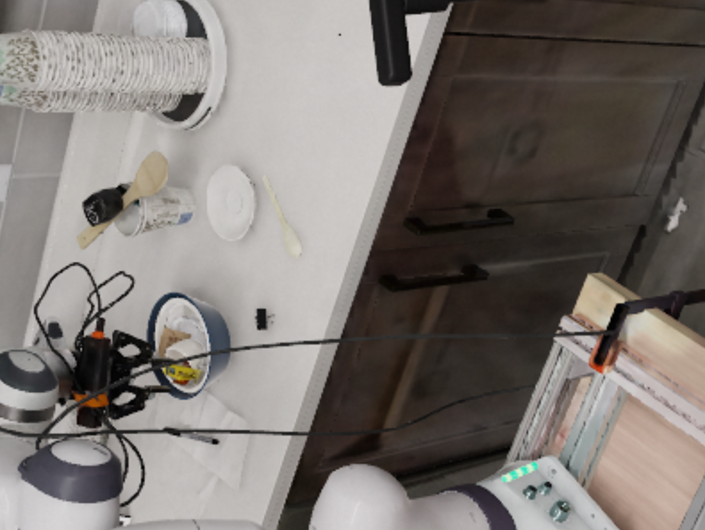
the small white plate near (223, 215) or the surface at (671, 466) nearer to camera -> The surface at (671, 466)
Find the real distance, not the image one, between the small white plate near (223, 215) and the cabinet door near (484, 177). No need to be exact. -> 0.4 m
Tell me how far into the scene the cabinet door near (484, 177) sits, measured from the camera. No need to be exact. -> 2.1 m
Need depth of the surface at (675, 204) from the camera. No need to be exact. -> 2.5 m
Can you tell me whether the surface at (381, 57) or the surface at (49, 241) is closer to the camera? -> The surface at (381, 57)
Distance of the surface at (481, 380) from the lens? No need to be exact. -> 2.4 m
